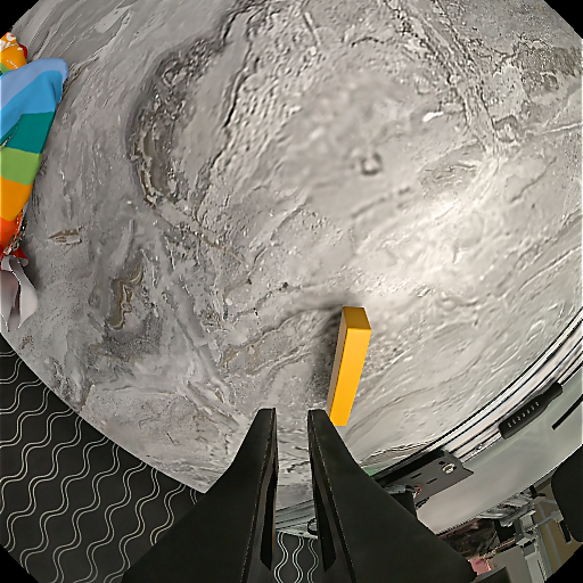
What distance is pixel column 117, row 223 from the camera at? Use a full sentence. Pixel column 117, row 223 lies at roughly 158 millimeters from the camera.
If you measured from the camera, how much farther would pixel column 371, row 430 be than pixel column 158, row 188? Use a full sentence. The depth offset of pixel column 371, row 430 relative to pixel column 158, row 188 is 75 millimeters.
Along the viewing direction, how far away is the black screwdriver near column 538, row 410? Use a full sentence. From the lens, the black screwdriver near column 538, row 410 is about 178 millimeters away.
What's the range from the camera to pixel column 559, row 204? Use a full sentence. The camera is separated from pixel column 559, row 204 by 120 millimeters.
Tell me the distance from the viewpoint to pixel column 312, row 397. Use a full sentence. The photo places pixel column 312, row 397 at a depth of 206 millimeters.
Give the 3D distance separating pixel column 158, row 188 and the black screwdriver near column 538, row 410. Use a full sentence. distance from pixel column 158, row 188 to the black screwdriver near column 538, row 410 is roughly 404 millimeters
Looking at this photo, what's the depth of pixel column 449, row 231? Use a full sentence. Pixel column 449, row 231 is at a depth of 143 millimeters.
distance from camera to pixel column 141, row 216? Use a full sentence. Pixel column 141, row 216 sits 155 millimeters from the camera.
